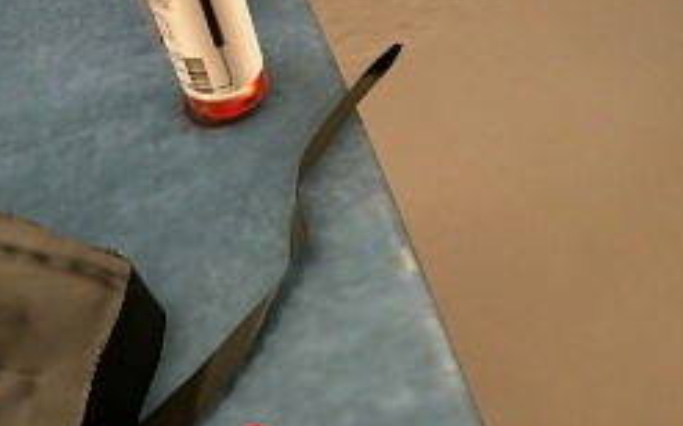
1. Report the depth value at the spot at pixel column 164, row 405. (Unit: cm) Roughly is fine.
48 centimeters
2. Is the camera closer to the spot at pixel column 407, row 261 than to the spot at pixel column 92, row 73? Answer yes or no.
yes
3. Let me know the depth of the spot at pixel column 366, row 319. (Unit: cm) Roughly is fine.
50 centimeters
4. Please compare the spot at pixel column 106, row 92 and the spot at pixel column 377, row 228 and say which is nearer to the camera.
the spot at pixel column 377, row 228
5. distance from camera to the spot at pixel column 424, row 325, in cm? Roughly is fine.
49 centimeters
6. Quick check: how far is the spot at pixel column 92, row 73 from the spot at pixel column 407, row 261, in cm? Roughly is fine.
34 centimeters
